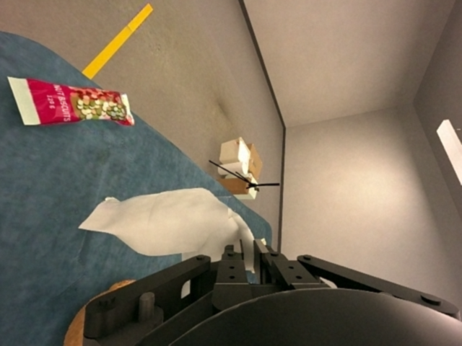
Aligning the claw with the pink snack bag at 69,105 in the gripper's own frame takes 27 cm left and 19 cm up.
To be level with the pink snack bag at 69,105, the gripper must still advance 12 cm.
